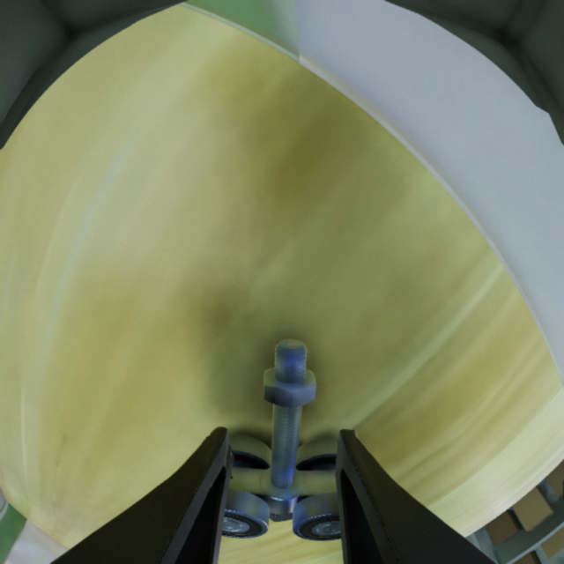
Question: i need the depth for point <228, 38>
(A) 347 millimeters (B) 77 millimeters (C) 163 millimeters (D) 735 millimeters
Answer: (B)

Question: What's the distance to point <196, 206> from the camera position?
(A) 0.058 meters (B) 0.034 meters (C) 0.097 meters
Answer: (C)

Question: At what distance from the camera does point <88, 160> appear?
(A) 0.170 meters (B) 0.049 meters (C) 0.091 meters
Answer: (C)

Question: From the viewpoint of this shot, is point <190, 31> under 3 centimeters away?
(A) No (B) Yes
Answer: (A)

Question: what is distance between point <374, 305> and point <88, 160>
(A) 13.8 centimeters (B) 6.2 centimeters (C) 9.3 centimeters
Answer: (A)

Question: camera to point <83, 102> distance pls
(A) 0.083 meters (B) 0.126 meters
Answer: (A)

